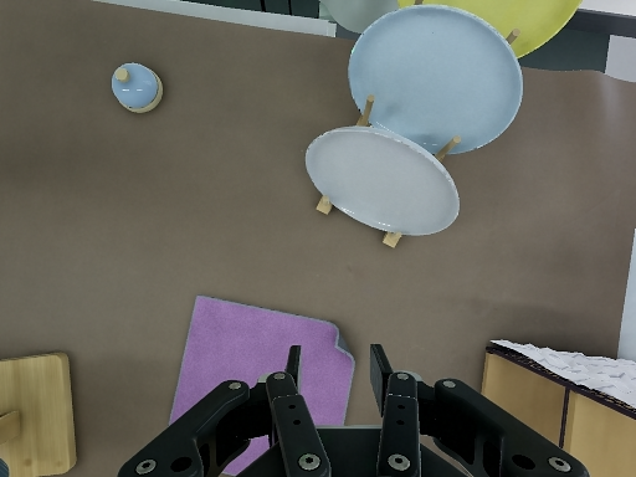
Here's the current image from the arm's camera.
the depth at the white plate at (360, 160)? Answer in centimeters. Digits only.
39.4
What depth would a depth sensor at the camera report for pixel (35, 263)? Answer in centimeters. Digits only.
51.5
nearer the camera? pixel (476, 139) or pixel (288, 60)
pixel (476, 139)
